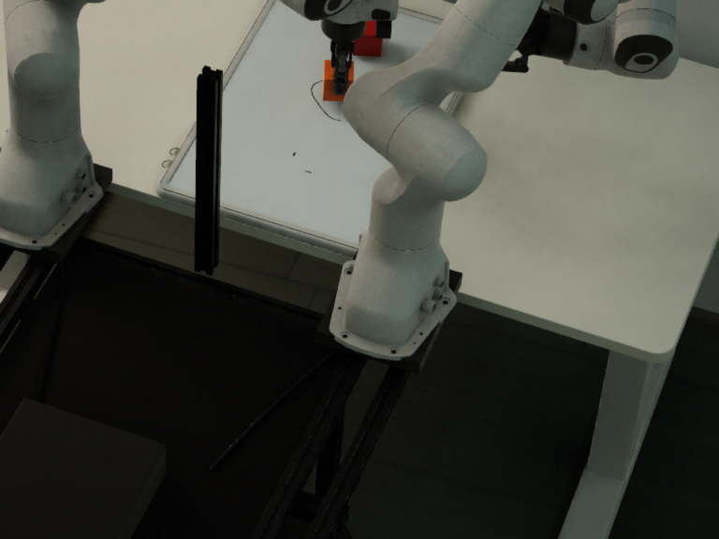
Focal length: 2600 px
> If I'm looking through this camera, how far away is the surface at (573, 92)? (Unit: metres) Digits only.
4.51
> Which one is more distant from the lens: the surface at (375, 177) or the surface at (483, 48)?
surface at (375, 177)
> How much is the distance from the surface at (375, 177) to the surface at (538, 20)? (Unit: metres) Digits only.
0.38
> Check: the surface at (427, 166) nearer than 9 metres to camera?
yes
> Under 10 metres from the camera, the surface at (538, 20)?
yes
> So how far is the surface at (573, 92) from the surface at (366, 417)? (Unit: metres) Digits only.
0.87
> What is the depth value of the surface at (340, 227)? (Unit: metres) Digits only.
4.24
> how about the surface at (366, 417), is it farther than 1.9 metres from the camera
yes
